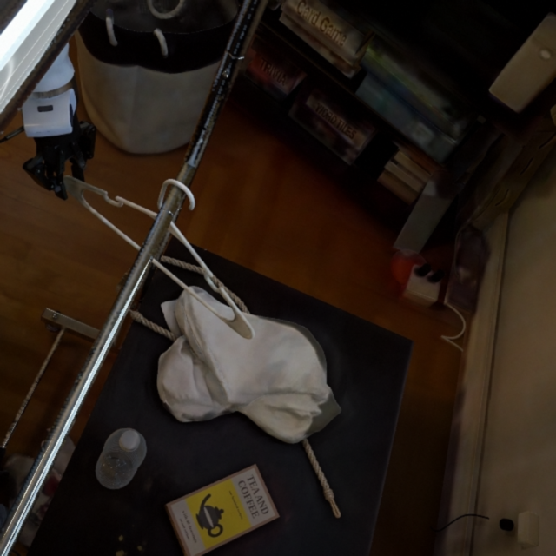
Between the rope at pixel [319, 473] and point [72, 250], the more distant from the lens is point [72, 250].
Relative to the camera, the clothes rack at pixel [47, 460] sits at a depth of 0.82 m.
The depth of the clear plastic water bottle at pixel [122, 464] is 1.09 m.
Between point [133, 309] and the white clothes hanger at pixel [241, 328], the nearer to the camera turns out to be the white clothes hanger at pixel [241, 328].
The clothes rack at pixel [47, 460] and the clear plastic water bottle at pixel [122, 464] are 0.29 m apart.
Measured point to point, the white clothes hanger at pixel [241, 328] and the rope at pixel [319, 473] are 0.34 m apart.
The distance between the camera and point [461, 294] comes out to 2.20 m.
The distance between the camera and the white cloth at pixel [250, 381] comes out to 1.33 m.
